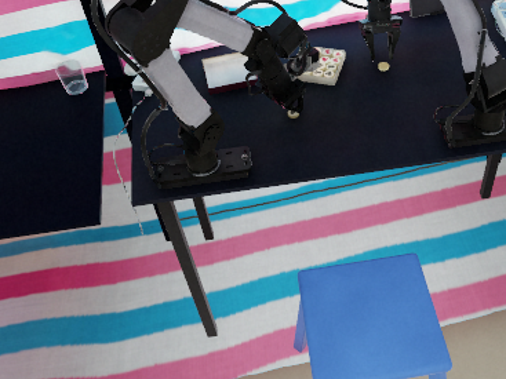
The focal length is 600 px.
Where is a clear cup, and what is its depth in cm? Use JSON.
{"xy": [76, 84], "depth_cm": 146.5}
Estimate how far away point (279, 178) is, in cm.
126.1
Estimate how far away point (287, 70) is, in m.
1.299
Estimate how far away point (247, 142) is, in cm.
133.9
